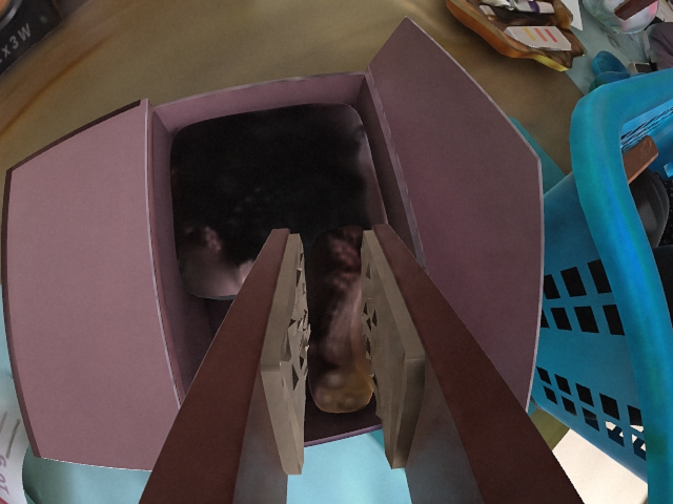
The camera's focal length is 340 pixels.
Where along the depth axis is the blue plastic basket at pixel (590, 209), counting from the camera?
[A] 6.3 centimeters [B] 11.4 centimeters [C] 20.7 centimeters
[A]

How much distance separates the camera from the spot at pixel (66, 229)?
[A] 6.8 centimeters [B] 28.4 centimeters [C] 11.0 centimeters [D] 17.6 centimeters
[C]

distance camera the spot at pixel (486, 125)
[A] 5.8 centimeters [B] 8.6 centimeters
[B]

